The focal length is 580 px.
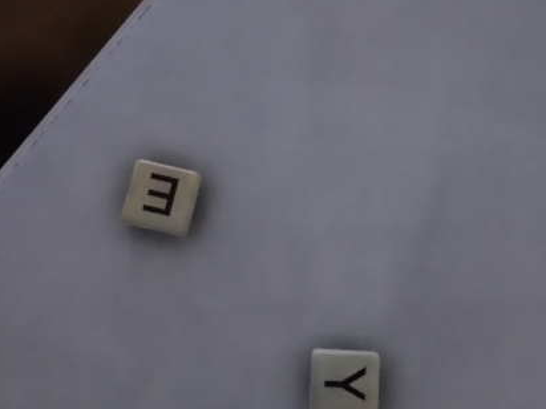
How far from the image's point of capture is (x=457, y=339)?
0.525ft

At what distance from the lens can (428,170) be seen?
16.8cm

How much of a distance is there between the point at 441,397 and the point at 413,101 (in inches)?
3.37

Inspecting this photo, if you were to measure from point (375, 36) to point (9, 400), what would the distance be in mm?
150

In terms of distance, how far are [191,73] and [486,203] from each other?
9.5 cm

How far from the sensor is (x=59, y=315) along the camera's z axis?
17.1cm

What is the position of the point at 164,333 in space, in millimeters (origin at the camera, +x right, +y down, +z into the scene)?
(-31, 37, 168)

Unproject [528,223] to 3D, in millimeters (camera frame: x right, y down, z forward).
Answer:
(73, 6, 163)

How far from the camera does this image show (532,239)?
16.2 cm

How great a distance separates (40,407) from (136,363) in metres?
0.030

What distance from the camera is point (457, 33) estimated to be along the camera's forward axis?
6.80 inches

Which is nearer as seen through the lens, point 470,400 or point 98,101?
point 470,400

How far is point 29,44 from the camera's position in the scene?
2.793 ft

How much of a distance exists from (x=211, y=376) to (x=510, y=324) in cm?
8.6

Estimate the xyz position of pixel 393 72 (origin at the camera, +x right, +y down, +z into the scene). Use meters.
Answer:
(0.036, -0.039, 0.173)

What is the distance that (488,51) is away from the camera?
171mm

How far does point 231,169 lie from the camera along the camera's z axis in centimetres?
17.3

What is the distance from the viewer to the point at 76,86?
18.9 cm

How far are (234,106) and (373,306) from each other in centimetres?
7.1
